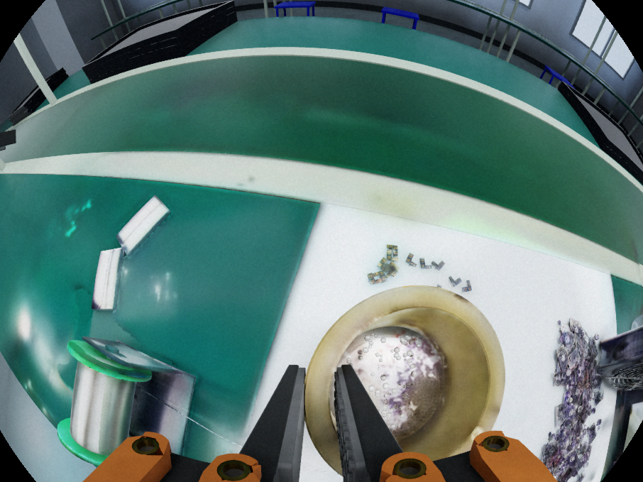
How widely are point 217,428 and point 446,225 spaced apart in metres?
0.269

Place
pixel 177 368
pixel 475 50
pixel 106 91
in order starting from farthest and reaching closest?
pixel 475 50 → pixel 106 91 → pixel 177 368

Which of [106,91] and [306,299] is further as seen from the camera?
[106,91]

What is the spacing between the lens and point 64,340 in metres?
0.163

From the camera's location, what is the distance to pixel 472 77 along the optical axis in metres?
0.402

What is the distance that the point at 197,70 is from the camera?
40.1 centimetres

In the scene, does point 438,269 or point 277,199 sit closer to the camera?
point 438,269

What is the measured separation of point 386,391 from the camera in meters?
0.121

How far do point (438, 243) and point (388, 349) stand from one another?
0.413 ft

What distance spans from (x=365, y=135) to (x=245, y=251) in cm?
19.5

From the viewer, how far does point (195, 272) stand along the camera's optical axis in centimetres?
20.6

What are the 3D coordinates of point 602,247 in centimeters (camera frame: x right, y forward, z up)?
(43.5, 21.6, -0.6)

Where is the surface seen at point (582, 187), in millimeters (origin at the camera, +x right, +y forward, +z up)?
(466, 274, 99)

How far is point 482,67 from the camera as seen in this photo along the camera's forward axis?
0.447 meters

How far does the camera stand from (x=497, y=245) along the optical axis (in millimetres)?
217

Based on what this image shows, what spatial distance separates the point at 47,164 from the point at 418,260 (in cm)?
71.8

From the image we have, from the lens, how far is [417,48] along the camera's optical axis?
0.456 metres

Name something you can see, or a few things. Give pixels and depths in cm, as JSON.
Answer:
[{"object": "white block", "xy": [106, 264], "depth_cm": 20.0}]
